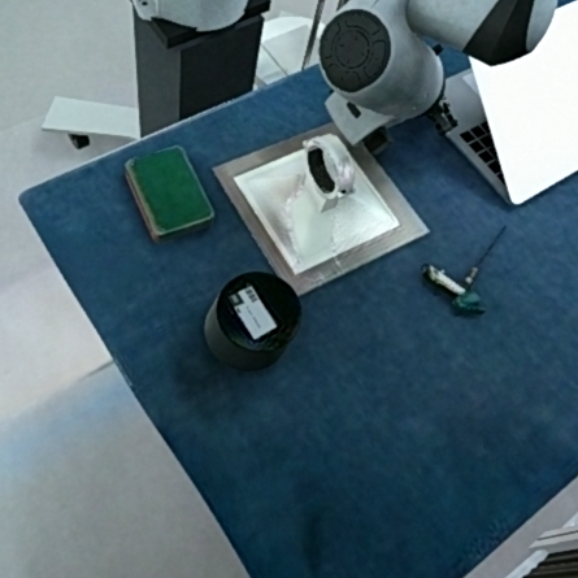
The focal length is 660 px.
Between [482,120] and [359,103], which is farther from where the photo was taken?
[482,120]

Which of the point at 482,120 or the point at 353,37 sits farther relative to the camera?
the point at 482,120

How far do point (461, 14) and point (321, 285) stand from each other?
324mm

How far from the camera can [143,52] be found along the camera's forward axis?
1.00 m

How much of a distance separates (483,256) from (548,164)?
16.3cm

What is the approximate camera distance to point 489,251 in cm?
80.7

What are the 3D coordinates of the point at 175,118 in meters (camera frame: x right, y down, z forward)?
(-0.178, -0.268, 1.022)

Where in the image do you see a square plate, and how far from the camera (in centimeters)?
(318,194), 75.3 centimeters

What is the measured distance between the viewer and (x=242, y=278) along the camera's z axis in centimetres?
65.4

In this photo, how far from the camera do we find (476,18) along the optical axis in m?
0.56

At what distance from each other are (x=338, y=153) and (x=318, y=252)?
0.417 feet

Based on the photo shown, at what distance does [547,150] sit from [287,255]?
0.37 meters

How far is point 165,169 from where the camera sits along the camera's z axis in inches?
30.24

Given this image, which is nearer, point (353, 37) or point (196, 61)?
point (353, 37)

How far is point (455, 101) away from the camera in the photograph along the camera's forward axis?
0.90m

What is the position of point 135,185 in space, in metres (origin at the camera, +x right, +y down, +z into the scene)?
(-0.177, -0.120, 0.753)

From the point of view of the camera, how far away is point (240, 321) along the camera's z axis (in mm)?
635

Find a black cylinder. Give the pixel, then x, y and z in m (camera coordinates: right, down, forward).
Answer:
(242, 330), at (-0.044, 0.038, 0.631)

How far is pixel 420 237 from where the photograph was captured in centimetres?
80.5
